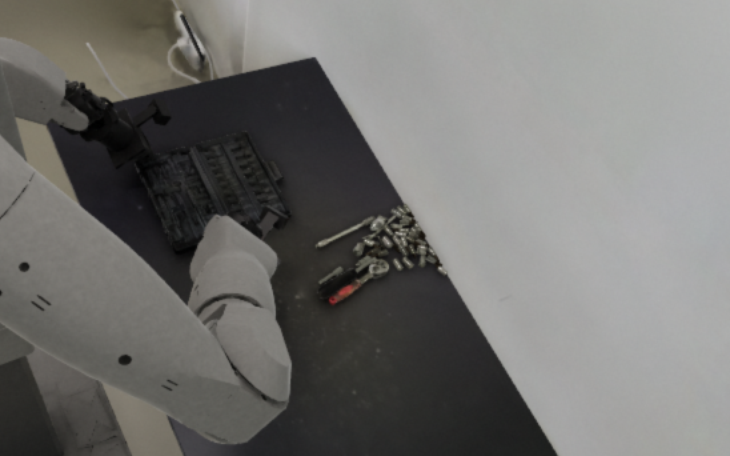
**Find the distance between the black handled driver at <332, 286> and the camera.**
1.48 m.

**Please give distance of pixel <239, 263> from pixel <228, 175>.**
0.64 m.

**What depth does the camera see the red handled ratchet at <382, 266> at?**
1.53 m.

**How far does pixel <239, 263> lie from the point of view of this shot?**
0.99 m.

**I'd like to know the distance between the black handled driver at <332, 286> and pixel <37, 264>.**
0.89 m.

